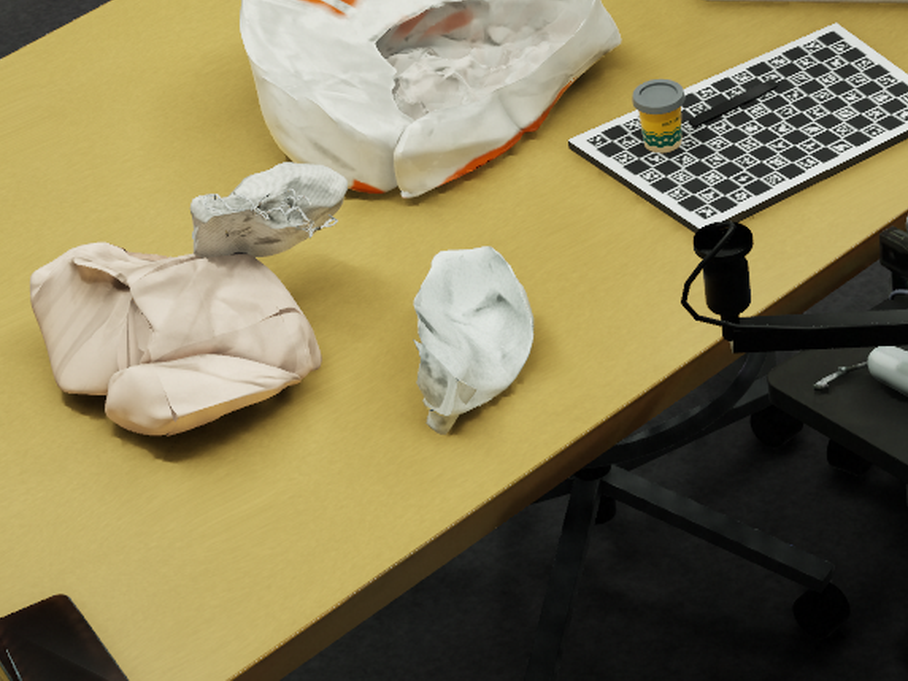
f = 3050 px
What is the width of the crumpled peach cloth at (221, 321)? -> 0.22 m
How far does the yellow container at (662, 103) sit from the white cloth at (480, 307)? -> 0.30 m
depth from camera for the white cloth at (480, 307) -> 2.67 m
